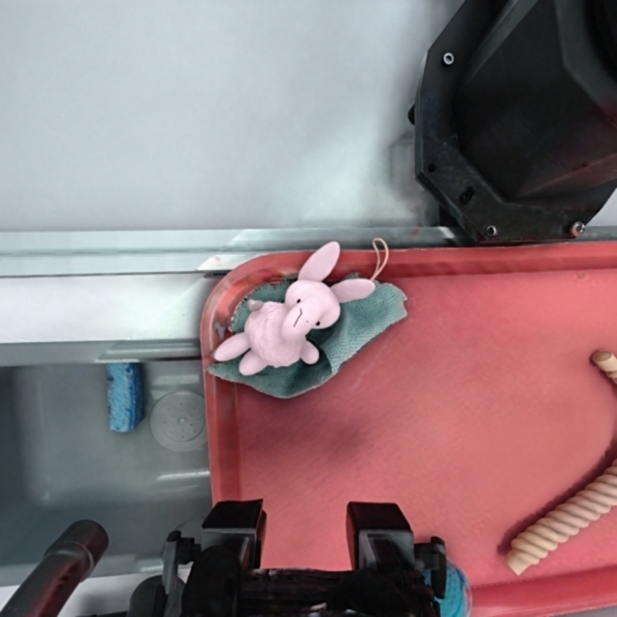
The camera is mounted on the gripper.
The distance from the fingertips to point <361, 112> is 29 cm.
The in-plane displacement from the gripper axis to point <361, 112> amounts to 4 cm to the right and 28 cm up.
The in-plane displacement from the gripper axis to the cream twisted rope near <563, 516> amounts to 21 cm to the right and 4 cm down.
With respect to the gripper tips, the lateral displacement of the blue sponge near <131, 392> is 16 cm to the left.
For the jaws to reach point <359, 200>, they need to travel 4 cm to the right, 22 cm up and 4 cm forward.
